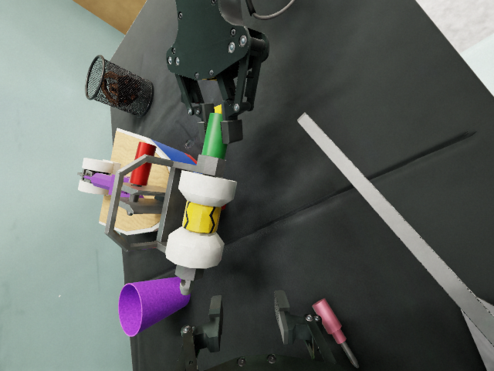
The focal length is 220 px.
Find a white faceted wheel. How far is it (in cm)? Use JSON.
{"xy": [210, 252], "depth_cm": 17.5}
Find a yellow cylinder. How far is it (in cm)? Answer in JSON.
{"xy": [207, 218], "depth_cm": 18.0}
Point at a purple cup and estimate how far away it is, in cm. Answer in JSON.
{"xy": [138, 311], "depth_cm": 31.0}
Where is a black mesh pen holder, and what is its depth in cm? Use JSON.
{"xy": [148, 87], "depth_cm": 45.5}
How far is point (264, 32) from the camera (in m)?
0.301
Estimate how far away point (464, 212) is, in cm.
16.5
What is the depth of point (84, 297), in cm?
60.3
